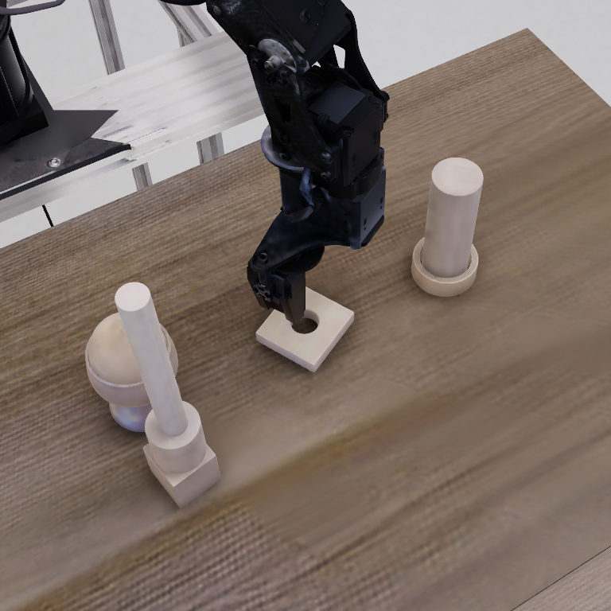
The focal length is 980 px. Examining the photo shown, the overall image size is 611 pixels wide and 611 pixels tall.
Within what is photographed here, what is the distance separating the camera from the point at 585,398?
1.875 feet

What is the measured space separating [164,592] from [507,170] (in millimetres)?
360

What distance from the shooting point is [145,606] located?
51.0 cm

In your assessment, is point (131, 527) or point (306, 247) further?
point (131, 527)

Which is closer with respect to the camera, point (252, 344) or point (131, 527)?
point (131, 527)

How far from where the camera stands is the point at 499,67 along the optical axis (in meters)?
0.731

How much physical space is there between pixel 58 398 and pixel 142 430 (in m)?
0.058

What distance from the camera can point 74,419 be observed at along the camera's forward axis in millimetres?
573

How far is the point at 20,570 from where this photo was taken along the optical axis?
0.523 m

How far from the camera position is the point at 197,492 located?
1.769ft

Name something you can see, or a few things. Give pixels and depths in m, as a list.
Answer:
- ring (424, 279): 0.608 m
- small cylinder (193, 449): 0.505 m
- cube block (186, 482): 0.522 m
- thin cylinder (171, 406): 0.473 m
- thick cylinder (456, 222): 0.563 m
- square block (326, 313): 0.598 m

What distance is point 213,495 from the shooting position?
1.784 feet

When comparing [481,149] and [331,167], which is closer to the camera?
[331,167]

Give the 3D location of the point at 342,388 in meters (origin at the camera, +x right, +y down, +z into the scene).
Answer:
(0.022, 0.049, 0.580)

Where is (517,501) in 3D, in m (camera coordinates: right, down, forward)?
(0.116, 0.108, 0.537)

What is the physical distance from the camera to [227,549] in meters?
0.526

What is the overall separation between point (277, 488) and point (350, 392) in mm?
73

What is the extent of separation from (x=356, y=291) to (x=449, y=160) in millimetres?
108
